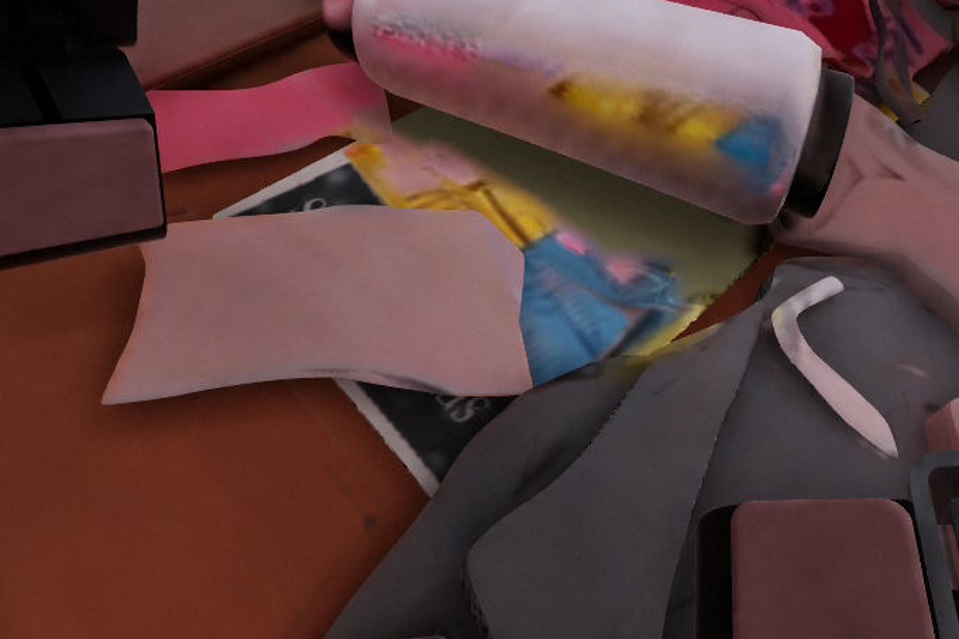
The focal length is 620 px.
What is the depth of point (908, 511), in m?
0.07
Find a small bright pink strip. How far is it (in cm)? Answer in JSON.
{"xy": [265, 107], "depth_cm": 16.0}
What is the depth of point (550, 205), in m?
0.15
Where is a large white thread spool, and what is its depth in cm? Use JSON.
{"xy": [681, 76], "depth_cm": 12.0}
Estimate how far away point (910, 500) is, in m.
0.08
